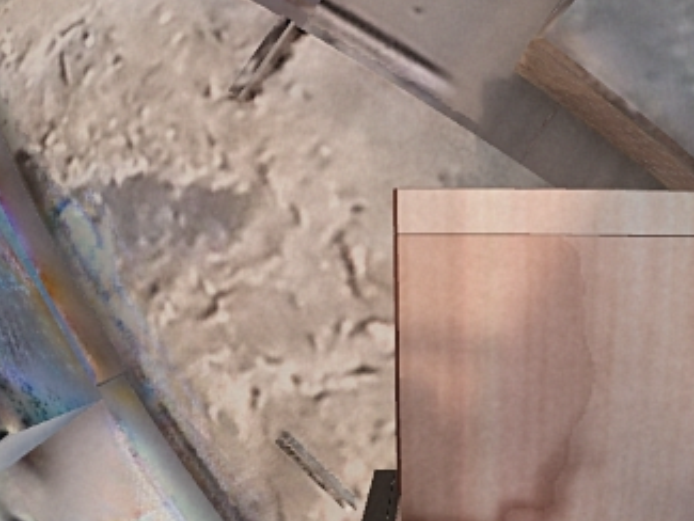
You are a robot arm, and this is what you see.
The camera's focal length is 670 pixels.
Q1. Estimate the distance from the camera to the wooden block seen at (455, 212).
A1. 126 mm.

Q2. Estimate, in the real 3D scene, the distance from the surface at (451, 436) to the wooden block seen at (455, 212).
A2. 45 mm.

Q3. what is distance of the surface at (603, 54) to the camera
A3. 187 mm.

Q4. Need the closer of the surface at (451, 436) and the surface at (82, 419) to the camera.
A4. The surface at (451, 436).

